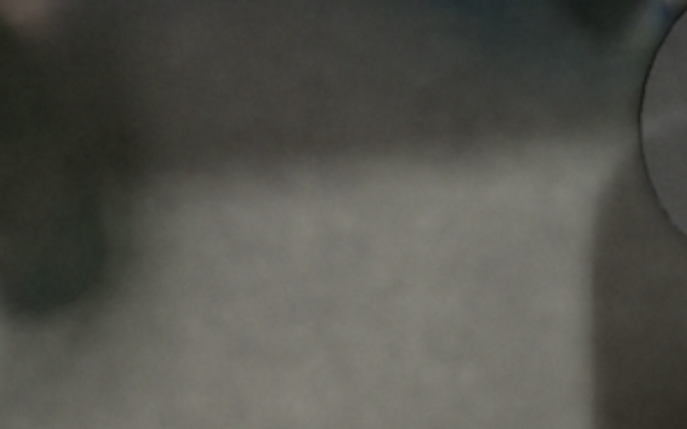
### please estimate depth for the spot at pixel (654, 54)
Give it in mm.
926 mm

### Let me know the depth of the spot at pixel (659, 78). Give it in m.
0.920 m

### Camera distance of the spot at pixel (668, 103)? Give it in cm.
91.9 cm

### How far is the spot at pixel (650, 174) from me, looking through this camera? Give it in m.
0.929 m

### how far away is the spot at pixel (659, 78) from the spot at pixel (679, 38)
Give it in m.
0.036 m

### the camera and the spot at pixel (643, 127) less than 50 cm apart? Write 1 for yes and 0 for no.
0

